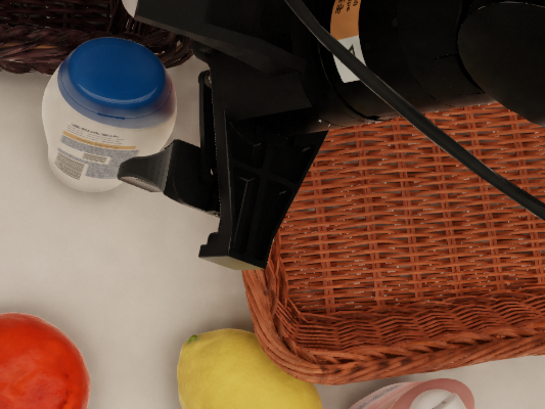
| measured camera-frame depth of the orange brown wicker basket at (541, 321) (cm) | 72 |
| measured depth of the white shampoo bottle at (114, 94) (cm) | 58 |
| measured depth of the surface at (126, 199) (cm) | 75 |
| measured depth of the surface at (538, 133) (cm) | 80 |
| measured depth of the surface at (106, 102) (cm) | 58 |
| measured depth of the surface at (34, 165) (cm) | 74 |
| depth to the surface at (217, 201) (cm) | 54 |
